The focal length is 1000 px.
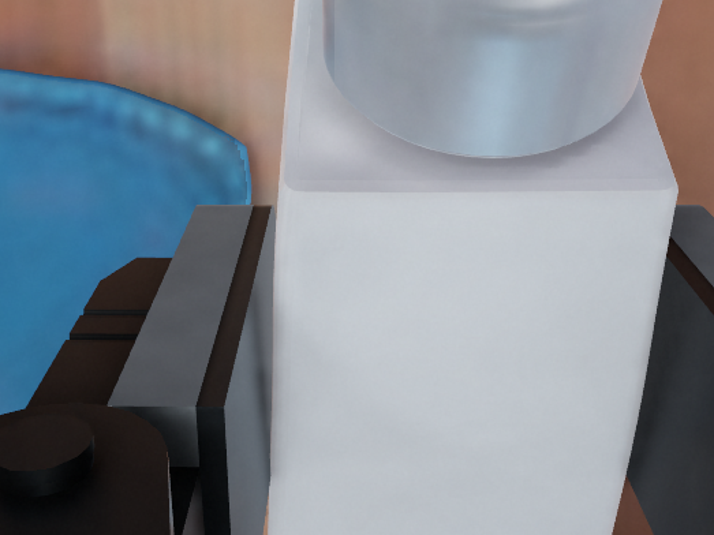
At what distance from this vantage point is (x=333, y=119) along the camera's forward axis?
0.222 feet

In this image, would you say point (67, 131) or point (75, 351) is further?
point (67, 131)

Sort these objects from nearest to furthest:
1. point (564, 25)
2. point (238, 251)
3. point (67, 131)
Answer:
point (564, 25) → point (238, 251) → point (67, 131)

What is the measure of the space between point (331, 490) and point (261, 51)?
0.080 m

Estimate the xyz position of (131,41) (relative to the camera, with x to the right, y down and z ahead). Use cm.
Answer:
(-3.3, -3.4, 14.7)

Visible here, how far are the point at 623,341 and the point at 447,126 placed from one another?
2.4cm

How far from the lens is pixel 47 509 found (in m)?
0.046

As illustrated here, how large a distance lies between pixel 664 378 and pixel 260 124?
0.087 m

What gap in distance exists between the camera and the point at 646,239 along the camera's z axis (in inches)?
2.63

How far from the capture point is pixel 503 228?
66mm

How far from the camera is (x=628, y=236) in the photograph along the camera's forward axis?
6.7cm

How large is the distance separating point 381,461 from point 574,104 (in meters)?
0.038

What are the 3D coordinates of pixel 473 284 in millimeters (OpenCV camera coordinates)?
(8, 1, 70)

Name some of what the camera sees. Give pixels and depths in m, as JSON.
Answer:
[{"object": "white container", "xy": [497, 243], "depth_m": 0.067}]

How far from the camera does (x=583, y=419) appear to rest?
0.265 feet

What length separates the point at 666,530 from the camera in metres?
0.077

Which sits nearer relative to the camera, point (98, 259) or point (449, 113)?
point (449, 113)

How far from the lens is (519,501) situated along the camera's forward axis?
9.0 centimetres
